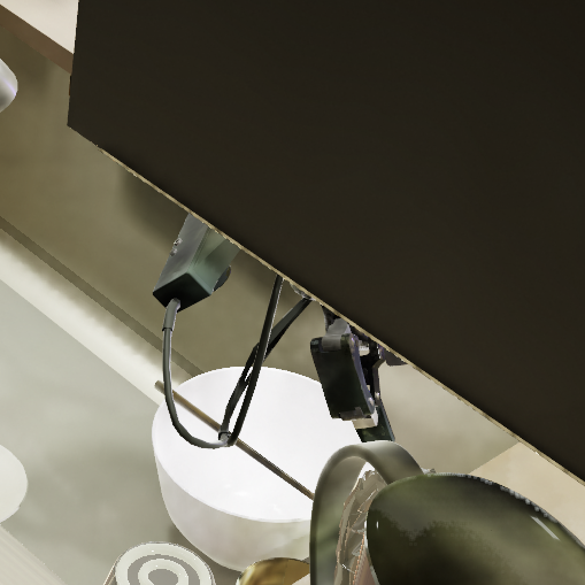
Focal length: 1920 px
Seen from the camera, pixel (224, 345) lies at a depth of 5 ft.
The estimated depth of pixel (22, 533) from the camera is 5 ft.
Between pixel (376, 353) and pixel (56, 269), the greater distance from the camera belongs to pixel (56, 269).
